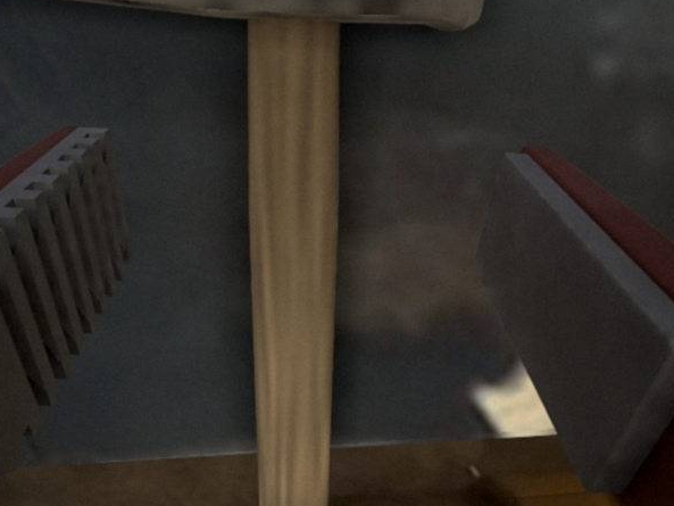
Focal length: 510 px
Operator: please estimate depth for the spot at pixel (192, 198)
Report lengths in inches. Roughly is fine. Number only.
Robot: 6
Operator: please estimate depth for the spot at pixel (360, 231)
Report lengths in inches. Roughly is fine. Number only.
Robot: 6
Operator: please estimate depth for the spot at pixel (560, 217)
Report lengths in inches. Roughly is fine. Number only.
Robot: 2
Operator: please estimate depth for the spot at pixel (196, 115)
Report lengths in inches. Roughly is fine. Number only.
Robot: 6
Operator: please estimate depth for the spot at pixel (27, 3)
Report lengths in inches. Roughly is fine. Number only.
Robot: 5
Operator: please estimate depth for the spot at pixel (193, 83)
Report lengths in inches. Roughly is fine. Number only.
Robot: 6
